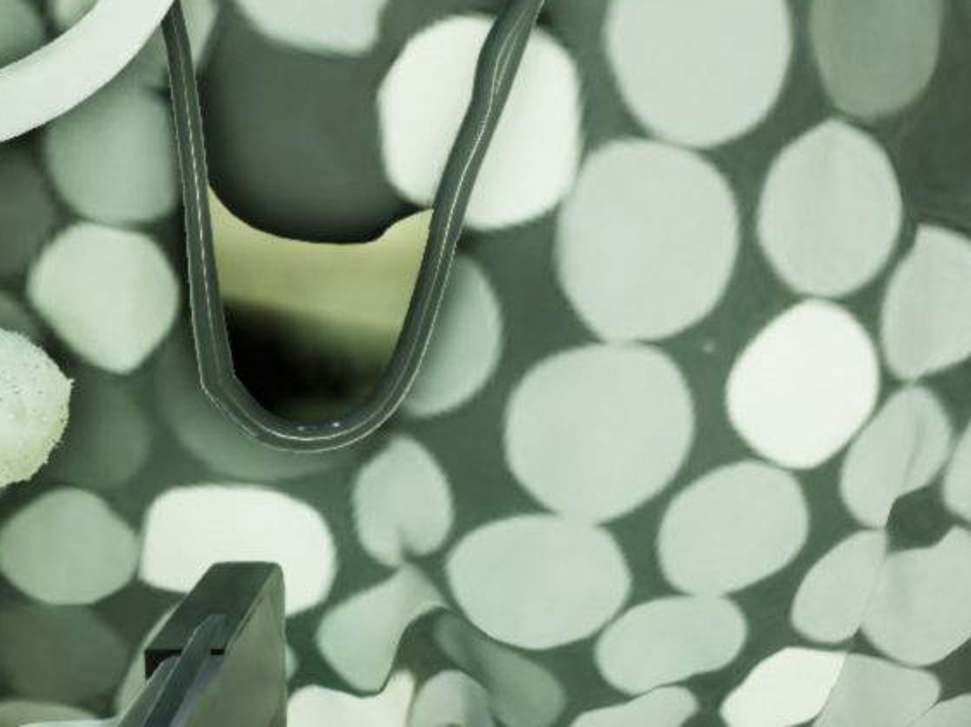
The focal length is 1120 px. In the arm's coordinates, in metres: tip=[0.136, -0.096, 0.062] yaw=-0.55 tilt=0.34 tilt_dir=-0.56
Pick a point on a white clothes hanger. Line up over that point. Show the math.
White clothes hanger: at (26, 94)
Where the gripper would land: (413, 373)
Error right in the image ≈ -0.070 m
Error up in the image ≈ 0.058 m
Image right, in the arm's axes = (cos(yaw), sin(yaw)) = (cos(-0.55), sin(-0.55)) = (0.853, -0.523)
Image up, in the arm's axes = (-sin(yaw), cos(yaw)) = (0.523, 0.853)
Move = error right × image right + error up × image up = -0.070 × (0.853, -0.523) + 0.058 × (0.523, 0.853) = (-0.029, 0.086) m
Target = tip + move = (0.136, -0.096) + (-0.029, 0.086) = (0.107, -0.010) m
Length of the move = √((-0.029)² + 0.086²) = 0.091 m
Lined up before moving (within 0.02 m)? 0.091 ≥ 0.02, so no
